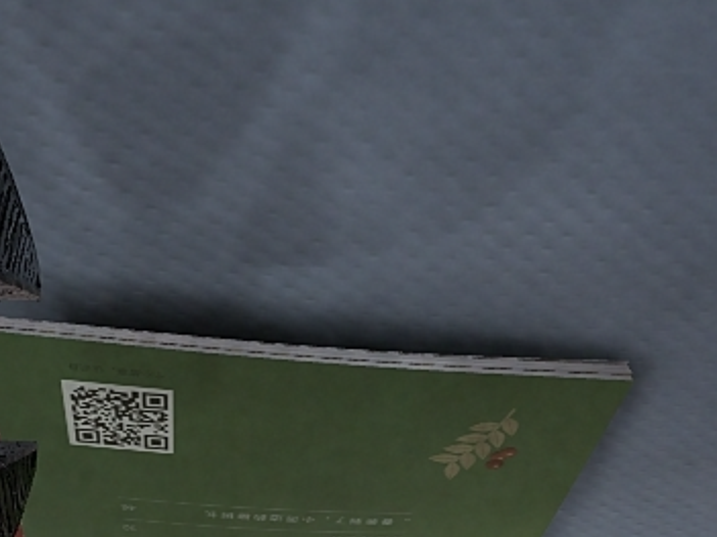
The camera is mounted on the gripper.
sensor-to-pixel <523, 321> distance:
24cm
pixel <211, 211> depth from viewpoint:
22cm
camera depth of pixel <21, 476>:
18cm
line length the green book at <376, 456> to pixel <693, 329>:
9cm
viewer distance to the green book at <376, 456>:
26cm
